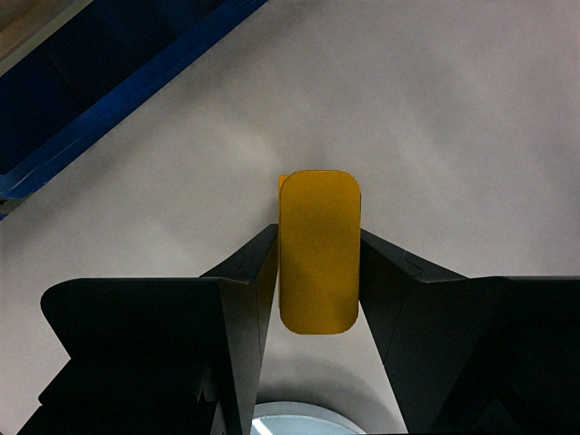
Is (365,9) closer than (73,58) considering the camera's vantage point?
Yes

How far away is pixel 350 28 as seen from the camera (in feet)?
0.496

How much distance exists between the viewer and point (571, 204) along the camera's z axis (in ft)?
0.534

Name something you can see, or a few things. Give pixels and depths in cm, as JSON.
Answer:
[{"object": "yellow block", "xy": [305, 264], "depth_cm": 8.2}]

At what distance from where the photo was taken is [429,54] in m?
0.154

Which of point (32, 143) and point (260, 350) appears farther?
point (32, 143)

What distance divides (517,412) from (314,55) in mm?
182

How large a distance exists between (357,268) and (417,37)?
0.552 ft

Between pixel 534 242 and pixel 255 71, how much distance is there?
0.756ft

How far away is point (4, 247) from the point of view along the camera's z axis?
151mm

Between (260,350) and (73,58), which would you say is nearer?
(260,350)

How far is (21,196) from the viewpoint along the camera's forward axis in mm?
214

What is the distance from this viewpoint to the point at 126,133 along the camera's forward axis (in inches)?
5.90

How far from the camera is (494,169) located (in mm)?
160

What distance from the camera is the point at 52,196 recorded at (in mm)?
150

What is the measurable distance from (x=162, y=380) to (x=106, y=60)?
22.61 inches

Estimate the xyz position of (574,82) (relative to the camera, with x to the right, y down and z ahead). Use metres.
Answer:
(0.198, -0.094, 0.158)

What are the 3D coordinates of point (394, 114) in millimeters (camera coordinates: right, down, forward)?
(71, -71, 155)
